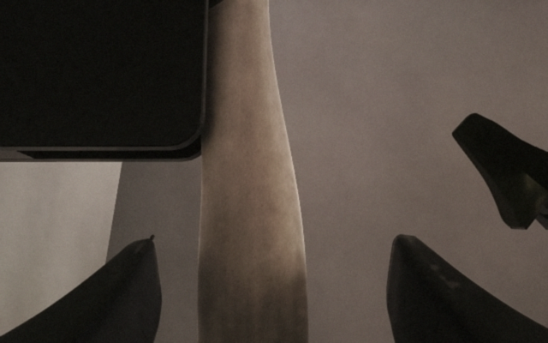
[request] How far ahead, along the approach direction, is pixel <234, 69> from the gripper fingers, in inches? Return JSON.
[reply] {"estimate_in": 1.0}
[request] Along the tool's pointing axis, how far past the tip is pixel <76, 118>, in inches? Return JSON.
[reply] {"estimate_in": 0.6}
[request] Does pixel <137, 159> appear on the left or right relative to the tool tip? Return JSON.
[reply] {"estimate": "left"}
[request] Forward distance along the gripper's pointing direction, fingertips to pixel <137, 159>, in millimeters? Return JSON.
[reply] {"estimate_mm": 24}
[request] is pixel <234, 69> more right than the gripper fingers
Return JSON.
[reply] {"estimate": false}
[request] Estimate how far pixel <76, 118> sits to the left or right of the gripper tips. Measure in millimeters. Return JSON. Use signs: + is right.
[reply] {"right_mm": -53}
